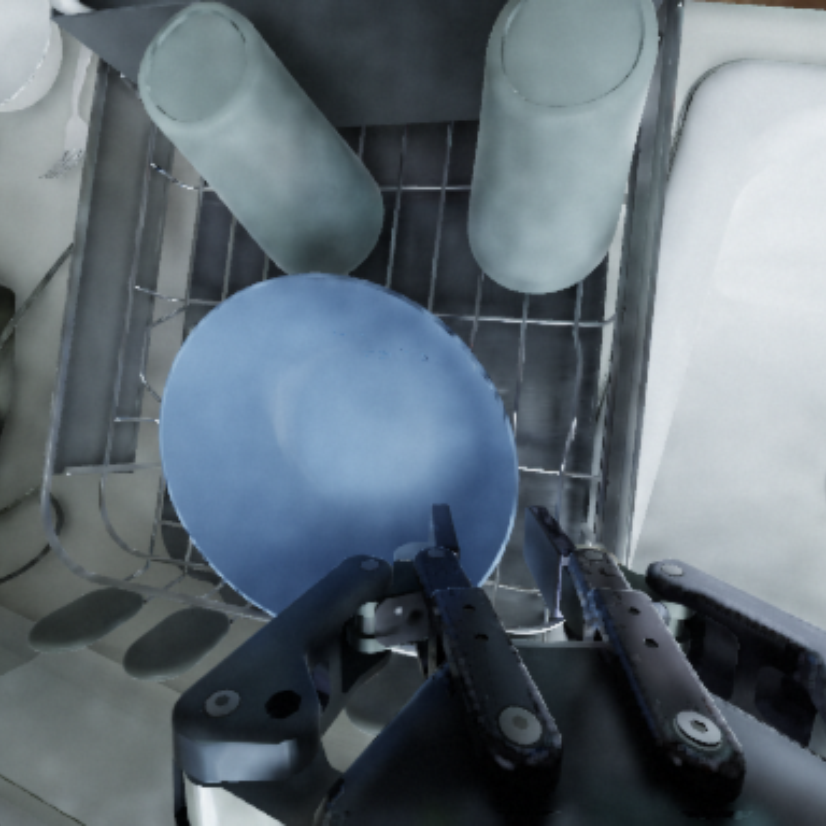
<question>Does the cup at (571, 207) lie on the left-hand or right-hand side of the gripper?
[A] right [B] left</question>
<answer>A</answer>
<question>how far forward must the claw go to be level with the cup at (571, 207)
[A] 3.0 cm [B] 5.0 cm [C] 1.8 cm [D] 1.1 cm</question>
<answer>B</answer>
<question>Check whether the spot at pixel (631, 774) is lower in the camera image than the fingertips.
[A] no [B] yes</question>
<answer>B</answer>
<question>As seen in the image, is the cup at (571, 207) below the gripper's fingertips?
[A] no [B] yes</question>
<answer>A</answer>
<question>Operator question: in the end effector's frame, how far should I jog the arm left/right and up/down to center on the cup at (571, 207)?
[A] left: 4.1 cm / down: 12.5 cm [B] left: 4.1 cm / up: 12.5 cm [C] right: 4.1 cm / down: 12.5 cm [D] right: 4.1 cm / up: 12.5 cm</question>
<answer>D</answer>
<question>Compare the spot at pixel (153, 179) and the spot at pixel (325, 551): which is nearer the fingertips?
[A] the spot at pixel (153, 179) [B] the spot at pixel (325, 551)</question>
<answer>B</answer>
